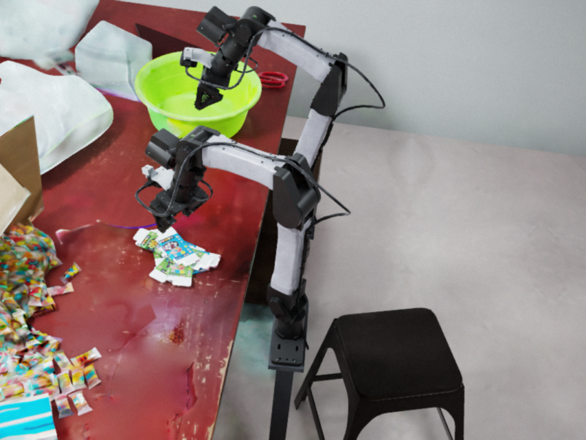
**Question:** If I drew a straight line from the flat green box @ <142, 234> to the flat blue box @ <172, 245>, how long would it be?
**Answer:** 0.09 m

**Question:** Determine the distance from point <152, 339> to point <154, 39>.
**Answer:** 1.32 m

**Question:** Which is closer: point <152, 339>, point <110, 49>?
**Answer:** point <152, 339>

